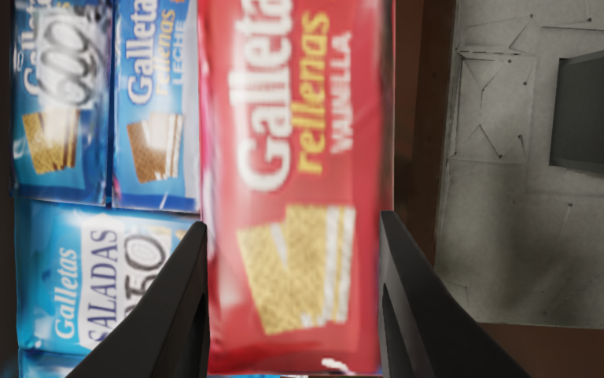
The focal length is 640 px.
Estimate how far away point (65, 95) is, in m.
0.262
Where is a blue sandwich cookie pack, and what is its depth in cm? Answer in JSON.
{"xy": [66, 83], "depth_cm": 26.2}
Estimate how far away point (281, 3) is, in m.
0.127
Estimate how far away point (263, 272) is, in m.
0.130
